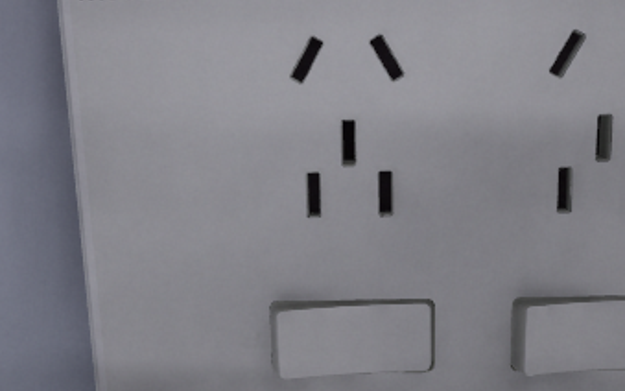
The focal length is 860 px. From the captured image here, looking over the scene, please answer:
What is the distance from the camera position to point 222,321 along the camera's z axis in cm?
15.6

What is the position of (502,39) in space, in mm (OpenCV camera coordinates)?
(32, -26, 145)

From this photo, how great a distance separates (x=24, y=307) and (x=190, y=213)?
0.179ft

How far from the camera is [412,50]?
0.479ft

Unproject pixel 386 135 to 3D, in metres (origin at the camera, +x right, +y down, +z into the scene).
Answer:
(0.013, -0.010, 0.149)

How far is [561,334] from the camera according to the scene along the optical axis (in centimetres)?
15.1

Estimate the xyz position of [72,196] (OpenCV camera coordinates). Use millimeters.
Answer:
(-49, 0, 180)

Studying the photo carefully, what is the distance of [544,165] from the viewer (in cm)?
14.8

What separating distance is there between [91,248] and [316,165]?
0.043 m

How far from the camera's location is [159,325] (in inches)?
6.18

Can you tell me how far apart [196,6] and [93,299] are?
5.5 cm

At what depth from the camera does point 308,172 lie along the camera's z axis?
151 millimetres

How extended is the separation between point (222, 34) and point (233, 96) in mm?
10

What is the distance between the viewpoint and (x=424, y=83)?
147mm

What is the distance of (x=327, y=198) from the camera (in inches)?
5.95

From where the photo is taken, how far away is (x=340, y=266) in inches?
6.03
